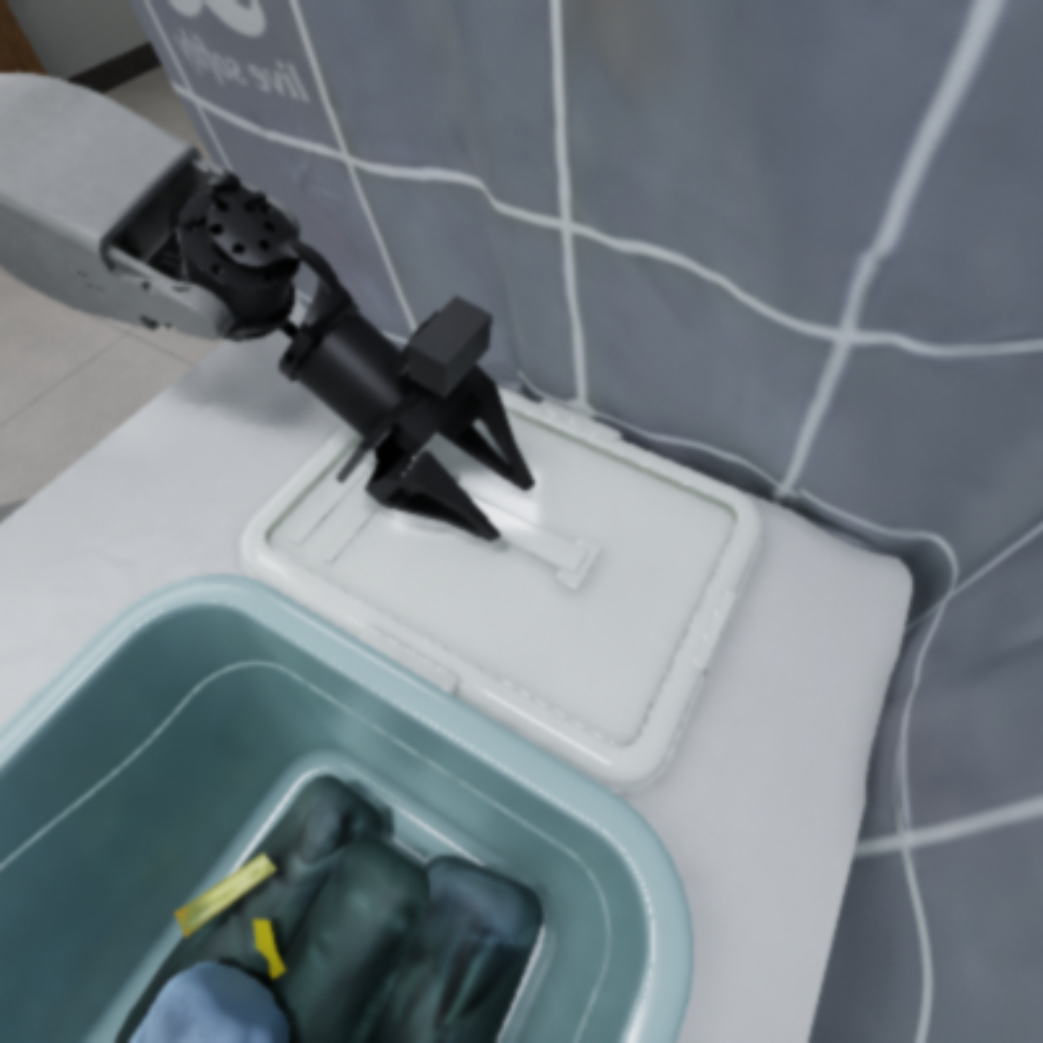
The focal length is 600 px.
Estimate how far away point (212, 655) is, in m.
0.25
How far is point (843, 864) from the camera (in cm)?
33.3
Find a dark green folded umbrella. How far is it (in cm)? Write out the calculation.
Pixel: (468, 997)
Edge pixels: (409, 947), (521, 982)
Size in pixels = √((521 - 409)² + (982 - 947)²) = 117 px
Real size ≈ 5.3 cm
Distance from the camera = focal length × real size / size in pixels = 600 × 5.3 / 117 = 27.2 cm
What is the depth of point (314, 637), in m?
0.21
